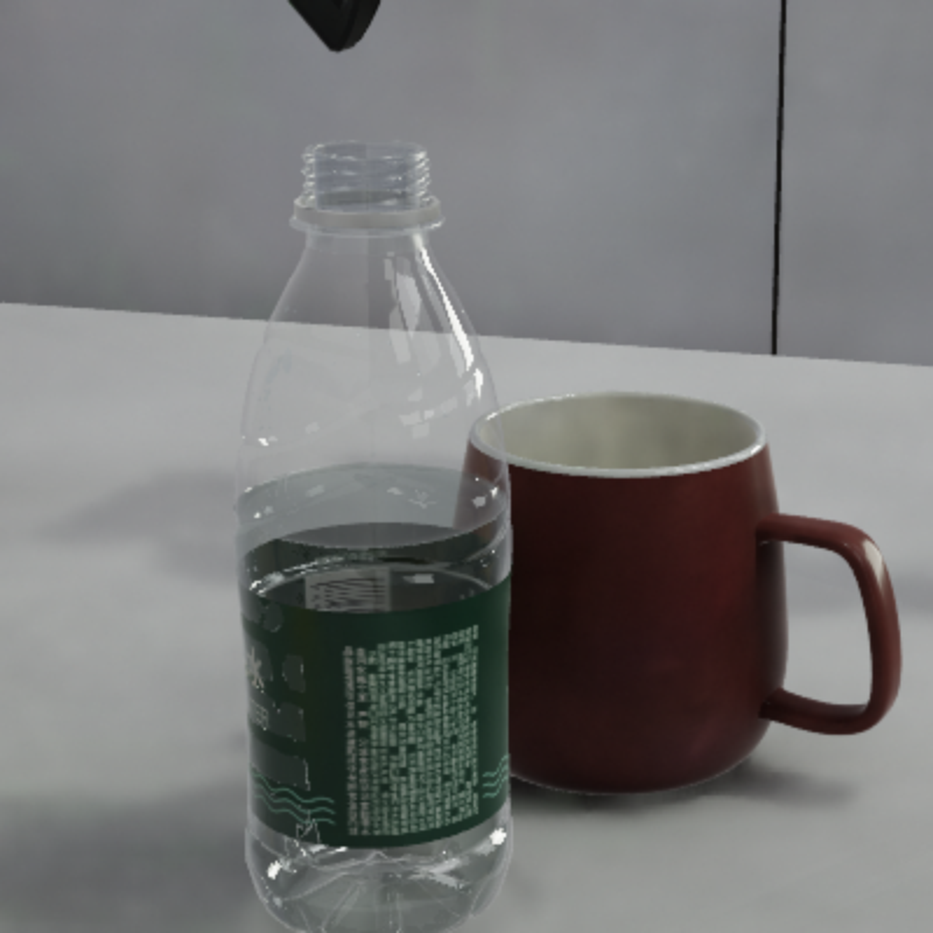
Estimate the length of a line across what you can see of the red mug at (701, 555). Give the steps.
Real size ≈ 10.7 cm
Edge pixels: (697, 398), (707, 781)
Size in the image = √((707 - 697)² + (781 - 398)²) = 383 px
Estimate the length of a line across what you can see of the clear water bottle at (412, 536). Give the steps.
Real size ≈ 5.9 cm
Edge pixels: (233, 536), (510, 536)
Size in the image = 510 - 233 = 277 px
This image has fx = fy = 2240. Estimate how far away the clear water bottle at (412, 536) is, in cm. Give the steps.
Distance from the camera = focal length · real size / size in the image = 2240 · 5.9 / 277 = 47.7 cm
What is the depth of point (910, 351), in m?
1.062
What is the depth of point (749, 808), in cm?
57.5
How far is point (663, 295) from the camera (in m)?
1.064
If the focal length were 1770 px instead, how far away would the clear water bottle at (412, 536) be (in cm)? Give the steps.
Distance from the camera = focal length · real size / size in the image = 1770 · 5.9 / 277 = 37.7 cm
